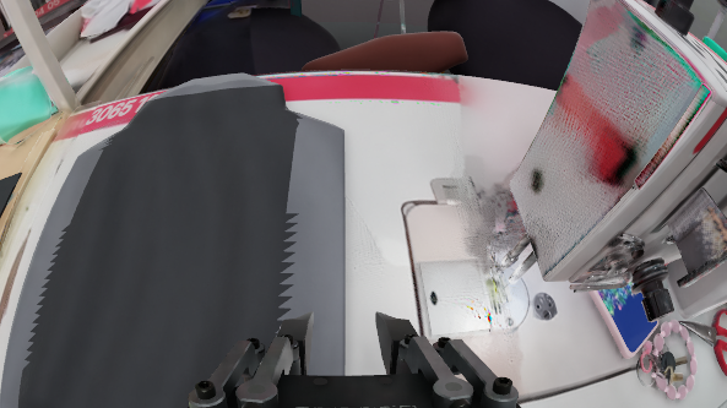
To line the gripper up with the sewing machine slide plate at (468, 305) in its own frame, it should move 9.9 cm to the right and 1.3 cm down.
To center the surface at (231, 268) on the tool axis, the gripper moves 8.7 cm to the left and 1.4 cm up.
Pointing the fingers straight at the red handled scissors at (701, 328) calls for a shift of 42.8 cm to the right and 5.8 cm down.
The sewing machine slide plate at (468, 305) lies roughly 11.0 cm from the fingertips.
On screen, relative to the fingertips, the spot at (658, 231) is higher.
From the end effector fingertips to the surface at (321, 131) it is 21.5 cm.
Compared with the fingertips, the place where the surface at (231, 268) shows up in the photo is higher.
